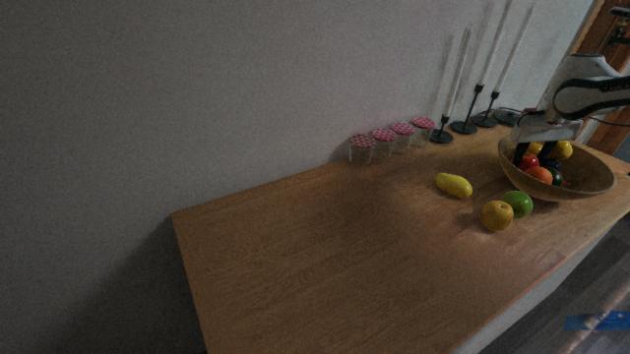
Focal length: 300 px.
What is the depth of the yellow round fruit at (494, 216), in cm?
78.8
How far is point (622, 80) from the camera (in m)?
0.631
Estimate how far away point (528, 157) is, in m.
0.960
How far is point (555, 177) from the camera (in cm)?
92.7
